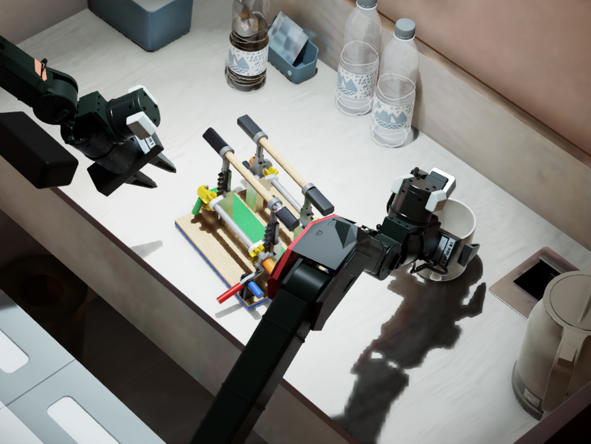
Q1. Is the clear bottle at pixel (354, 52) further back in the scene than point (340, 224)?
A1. Yep

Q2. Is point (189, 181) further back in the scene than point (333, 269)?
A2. Yep

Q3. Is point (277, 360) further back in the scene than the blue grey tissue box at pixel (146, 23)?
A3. Nope

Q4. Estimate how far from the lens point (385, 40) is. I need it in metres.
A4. 2.7m

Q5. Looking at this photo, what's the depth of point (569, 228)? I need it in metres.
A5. 2.6m

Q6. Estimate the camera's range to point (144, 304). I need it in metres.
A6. 2.6m

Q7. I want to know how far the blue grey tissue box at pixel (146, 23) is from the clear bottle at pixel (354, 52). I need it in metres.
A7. 0.4m

